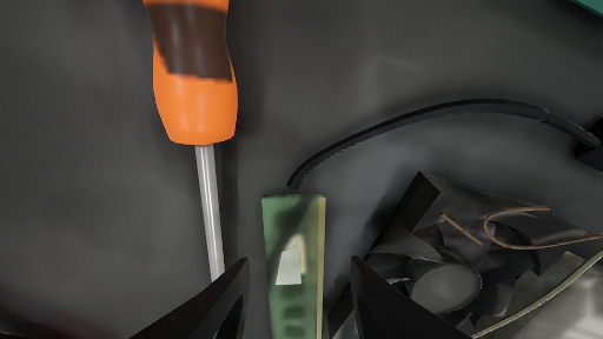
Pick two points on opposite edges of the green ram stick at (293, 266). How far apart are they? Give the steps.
Real span ~ 3.0 cm
Endpoints: (266, 266), (323, 266)
Span in pixels = 323 - 266 = 57 px
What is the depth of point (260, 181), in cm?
12.0
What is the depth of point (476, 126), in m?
0.11
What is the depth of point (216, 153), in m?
0.12
